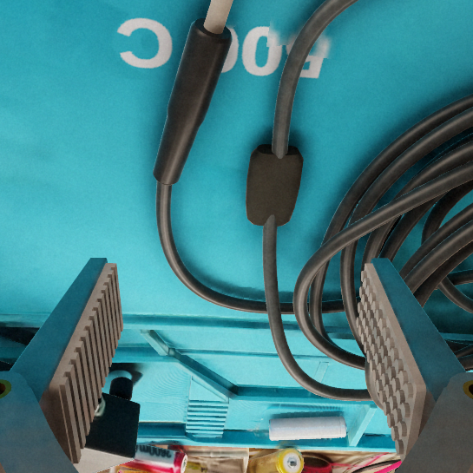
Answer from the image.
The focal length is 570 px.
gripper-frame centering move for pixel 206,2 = left: 0.4 in, up: 3.0 in
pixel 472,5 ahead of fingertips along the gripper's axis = 2.1 in
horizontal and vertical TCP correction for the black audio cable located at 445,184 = right: 2.9 in, up: 0.6 in
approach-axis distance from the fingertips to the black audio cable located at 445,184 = 1.7 in
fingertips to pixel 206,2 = 3.6 in
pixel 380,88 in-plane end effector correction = right: 2.0 in, up: 1.8 in
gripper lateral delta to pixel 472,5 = right: 3.0 in
